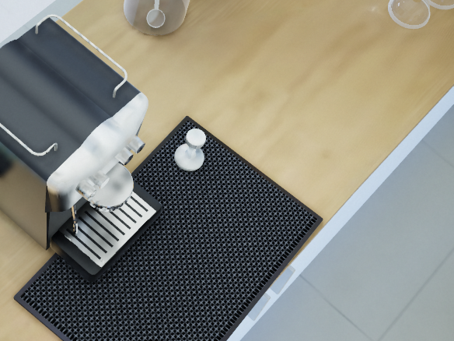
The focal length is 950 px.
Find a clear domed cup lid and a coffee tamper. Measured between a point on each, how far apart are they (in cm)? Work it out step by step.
Clear domed cup lid: at (404, 13), depth ≈ 179.9 cm
Coffee tamper: at (192, 162), depth ≈ 159.9 cm
Gap in the image plane ≈ 49.8 cm
Depth gap = 179.9 - 159.9 = 20.0 cm
Distance = √(gap in the image plane² + depth gap²) = √(49.8² + 20.0²) = 53.7 cm
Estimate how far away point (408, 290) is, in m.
2.461
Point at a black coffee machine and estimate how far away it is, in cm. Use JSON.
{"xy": [63, 137], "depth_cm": 129.2}
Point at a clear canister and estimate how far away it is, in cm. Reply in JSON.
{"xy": [155, 9], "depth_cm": 166.4}
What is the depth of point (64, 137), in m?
1.292
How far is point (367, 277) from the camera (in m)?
2.463
